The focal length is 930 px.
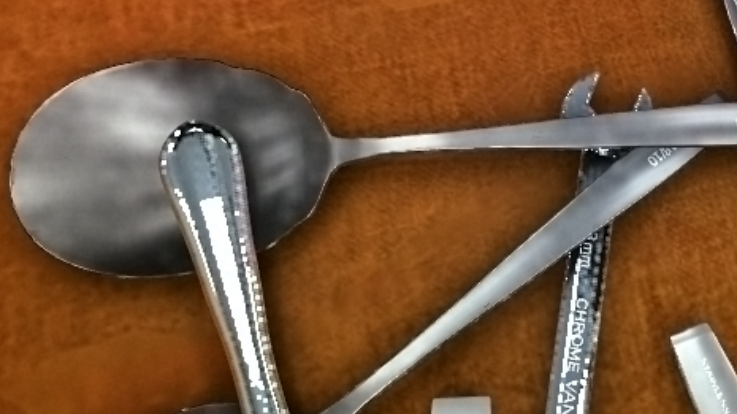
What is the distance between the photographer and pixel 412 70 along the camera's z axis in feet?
0.940

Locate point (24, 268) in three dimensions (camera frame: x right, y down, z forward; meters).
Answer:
(-0.091, 0.016, 0.278)

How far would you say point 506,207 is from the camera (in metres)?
0.271

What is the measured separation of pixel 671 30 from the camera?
28.1cm

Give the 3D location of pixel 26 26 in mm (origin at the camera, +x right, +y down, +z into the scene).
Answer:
(-101, -55, 300)

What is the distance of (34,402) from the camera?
0.878 feet

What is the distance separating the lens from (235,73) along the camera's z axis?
0.898ft

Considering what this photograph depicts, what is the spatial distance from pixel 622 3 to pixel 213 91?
0.128 metres

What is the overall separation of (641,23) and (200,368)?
0.541ft

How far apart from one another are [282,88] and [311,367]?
0.255 ft

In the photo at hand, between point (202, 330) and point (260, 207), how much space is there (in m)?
0.036

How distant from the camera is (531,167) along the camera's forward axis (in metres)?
0.274

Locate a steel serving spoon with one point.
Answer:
(121, 200)

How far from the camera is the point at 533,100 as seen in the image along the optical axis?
280 millimetres

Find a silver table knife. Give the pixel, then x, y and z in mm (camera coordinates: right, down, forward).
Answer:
(225, 235), at (-36, 7, 256)

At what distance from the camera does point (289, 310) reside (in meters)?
0.268
